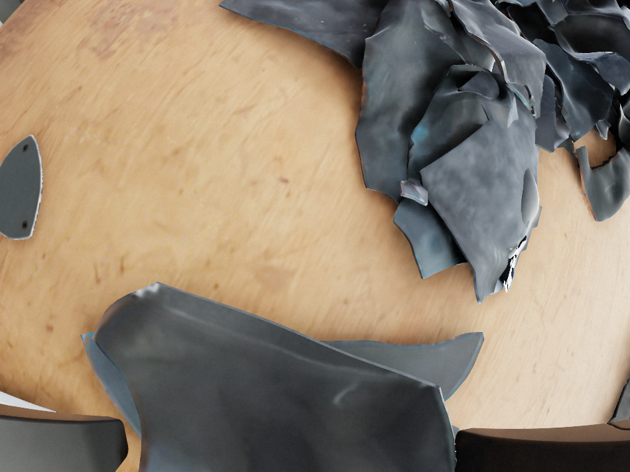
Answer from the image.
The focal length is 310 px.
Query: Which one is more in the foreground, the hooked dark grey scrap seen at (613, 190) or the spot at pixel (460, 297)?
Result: The spot at pixel (460, 297), it seems.
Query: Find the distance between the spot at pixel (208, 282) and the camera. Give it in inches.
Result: Depth: 4.0 in.
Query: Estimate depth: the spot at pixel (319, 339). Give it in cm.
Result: Somewhere near 10.4 cm.
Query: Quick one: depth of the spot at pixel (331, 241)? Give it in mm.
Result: It's roughly 110 mm from the lens.
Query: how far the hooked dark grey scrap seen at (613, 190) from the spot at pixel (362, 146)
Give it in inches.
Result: I'd say 7.0 in.
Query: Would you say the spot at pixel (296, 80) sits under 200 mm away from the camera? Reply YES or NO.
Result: YES
